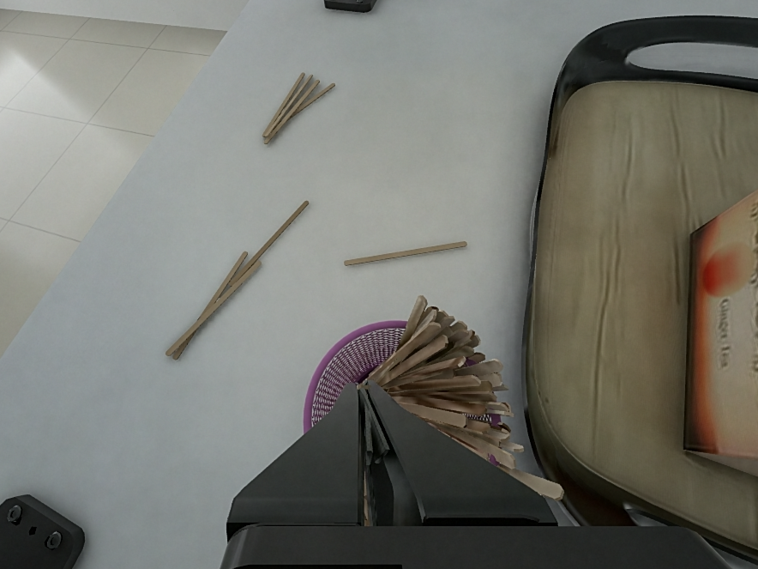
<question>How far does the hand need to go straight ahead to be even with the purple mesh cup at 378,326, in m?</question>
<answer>~0.052 m</answer>
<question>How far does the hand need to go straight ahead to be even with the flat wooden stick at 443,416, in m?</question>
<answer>~0.033 m</answer>
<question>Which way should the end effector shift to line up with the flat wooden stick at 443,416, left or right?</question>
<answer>right</answer>
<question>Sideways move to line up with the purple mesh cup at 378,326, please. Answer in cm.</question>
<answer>1.1 cm right</answer>
